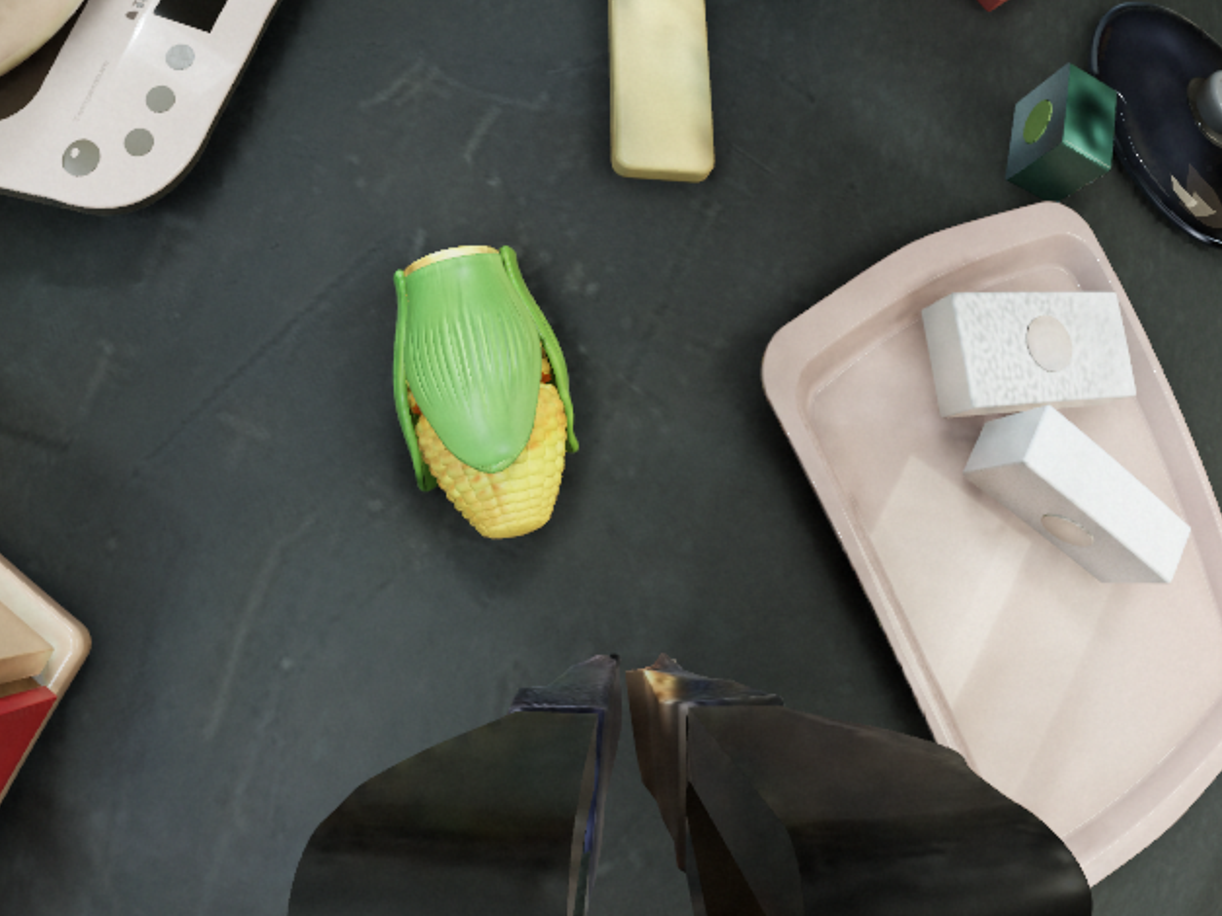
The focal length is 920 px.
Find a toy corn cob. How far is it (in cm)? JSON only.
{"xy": [482, 412], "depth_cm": 21.6}
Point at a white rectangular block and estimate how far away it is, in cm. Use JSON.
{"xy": [1000, 340], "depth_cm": 26.2}
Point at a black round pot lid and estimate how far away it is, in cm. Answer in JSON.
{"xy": [1197, 131], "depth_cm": 28.7}
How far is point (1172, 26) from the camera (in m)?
0.29
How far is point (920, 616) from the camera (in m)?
0.28
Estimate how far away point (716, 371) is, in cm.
27.3
